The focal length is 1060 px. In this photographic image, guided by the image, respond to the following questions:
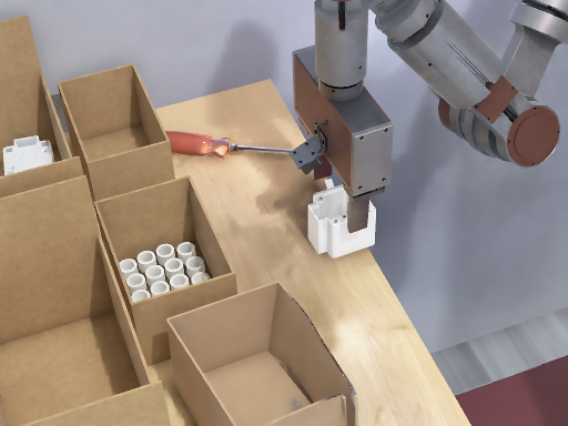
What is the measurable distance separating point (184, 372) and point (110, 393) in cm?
10.5

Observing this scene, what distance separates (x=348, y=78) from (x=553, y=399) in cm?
82.7

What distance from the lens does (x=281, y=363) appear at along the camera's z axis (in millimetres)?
1122

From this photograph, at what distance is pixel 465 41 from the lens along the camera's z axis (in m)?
1.06

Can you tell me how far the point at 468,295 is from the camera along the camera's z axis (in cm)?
200.8

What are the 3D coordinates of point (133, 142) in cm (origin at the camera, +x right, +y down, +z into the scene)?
(-19.5, -9.1, 137.0)

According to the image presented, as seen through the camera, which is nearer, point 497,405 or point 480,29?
point 480,29

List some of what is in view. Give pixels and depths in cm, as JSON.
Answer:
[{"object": "screwdriver", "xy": [196, 148], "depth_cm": 133.8}, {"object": "small cardboard box", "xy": [212, 353], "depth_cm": 109.4}]

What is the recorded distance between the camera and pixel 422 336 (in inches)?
80.52

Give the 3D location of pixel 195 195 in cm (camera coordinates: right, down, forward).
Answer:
(-9.7, -1.9, 115.9)

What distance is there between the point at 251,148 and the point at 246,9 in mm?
184

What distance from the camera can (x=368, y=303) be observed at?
1.18m

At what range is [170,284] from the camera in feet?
3.93

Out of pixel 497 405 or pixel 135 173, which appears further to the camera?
pixel 497 405

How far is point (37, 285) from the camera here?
1.11 meters

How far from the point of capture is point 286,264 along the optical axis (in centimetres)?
122.0

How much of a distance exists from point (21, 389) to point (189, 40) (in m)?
0.51

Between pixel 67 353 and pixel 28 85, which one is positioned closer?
pixel 67 353
